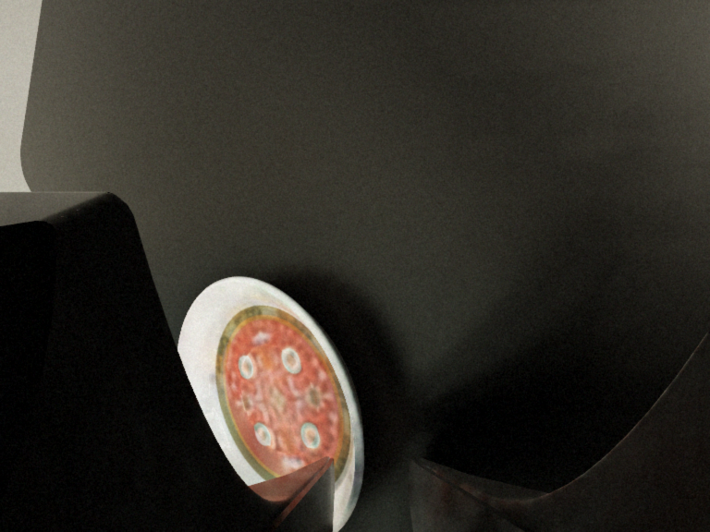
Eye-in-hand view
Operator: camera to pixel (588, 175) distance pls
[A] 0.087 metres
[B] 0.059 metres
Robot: A
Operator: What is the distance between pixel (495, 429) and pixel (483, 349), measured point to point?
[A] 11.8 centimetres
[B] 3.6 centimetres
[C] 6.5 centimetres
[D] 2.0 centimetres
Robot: D
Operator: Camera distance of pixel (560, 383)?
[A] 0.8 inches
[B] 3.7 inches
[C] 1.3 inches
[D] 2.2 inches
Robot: B
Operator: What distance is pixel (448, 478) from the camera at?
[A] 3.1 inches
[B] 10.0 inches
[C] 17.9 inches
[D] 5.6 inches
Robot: A
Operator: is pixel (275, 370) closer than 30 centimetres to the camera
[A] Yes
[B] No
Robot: A
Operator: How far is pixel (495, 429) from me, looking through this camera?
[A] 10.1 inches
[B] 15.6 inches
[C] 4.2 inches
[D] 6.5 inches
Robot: C
